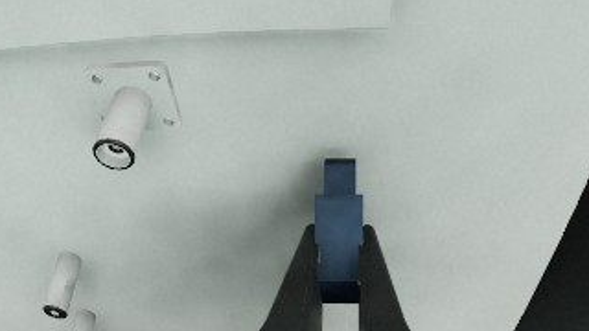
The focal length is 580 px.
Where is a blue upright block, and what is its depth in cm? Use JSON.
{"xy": [345, 274], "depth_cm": 10.6}
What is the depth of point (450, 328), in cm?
19.4
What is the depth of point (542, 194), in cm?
13.7
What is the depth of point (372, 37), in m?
0.102
